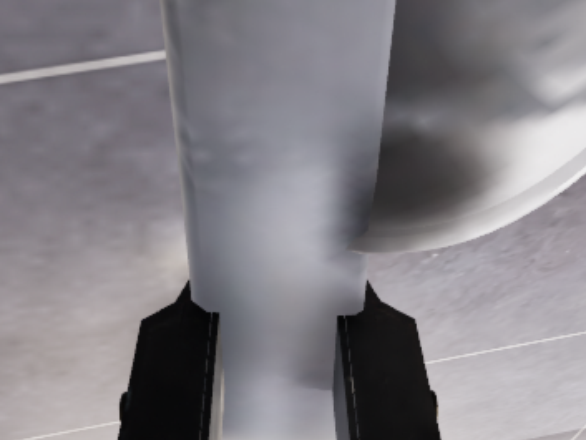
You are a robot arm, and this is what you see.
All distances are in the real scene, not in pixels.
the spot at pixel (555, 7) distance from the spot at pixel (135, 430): 7.7cm.
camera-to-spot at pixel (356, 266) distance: 12.5cm.
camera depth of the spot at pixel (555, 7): 9.5cm.
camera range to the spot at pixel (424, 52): 10.1cm.
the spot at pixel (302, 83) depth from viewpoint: 10.1cm.
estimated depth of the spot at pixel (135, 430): 11.1cm.
